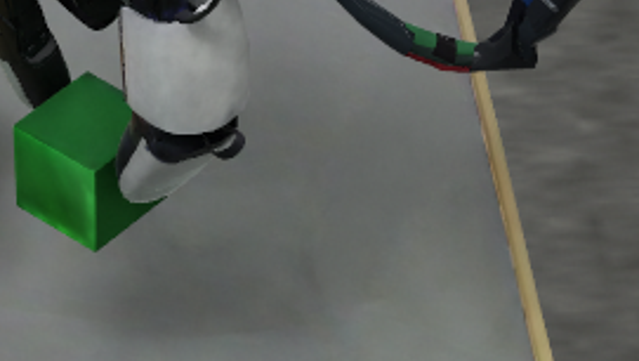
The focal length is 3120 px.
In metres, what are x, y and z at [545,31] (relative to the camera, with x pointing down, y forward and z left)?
(-0.044, 0.937, -0.068)

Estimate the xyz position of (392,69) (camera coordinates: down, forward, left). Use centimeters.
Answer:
(-4.7, 132.8, -3.1)

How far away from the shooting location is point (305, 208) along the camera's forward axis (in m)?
1.26

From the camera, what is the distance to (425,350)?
3.943 ft

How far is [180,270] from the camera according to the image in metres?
1.23

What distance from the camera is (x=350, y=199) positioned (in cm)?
126.5

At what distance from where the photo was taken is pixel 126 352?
1.19 meters

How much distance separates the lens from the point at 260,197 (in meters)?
1.26

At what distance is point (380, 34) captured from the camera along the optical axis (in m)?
0.94

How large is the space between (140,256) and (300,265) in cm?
6.4

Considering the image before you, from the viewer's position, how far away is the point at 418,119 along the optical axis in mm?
1304

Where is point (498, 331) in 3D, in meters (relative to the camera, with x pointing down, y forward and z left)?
(0.058, 1.211, -0.069)

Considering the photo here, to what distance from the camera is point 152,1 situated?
100.9 centimetres

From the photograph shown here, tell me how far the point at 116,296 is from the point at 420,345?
120mm

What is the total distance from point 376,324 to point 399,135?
0.11 meters
